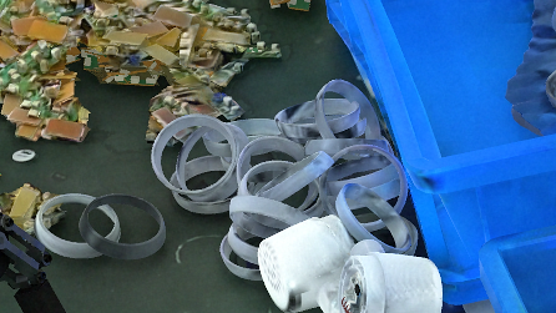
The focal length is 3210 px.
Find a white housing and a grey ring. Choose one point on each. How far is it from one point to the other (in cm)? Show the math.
White housing: pixel (309, 266), depth ~ 219.0 cm
Grey ring: pixel (120, 250), depth ~ 228.2 cm
Difference in the image plane ~ 13.1 cm
Depth difference = 228.2 - 219.0 = 9.2 cm
Distance = sqrt(difference in the image plane**2 + depth difference**2) = sqrt(13.1**2 + 9.2**2) = 16.0 cm
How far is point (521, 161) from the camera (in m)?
2.12
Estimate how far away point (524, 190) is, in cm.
215.5
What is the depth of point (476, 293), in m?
2.20
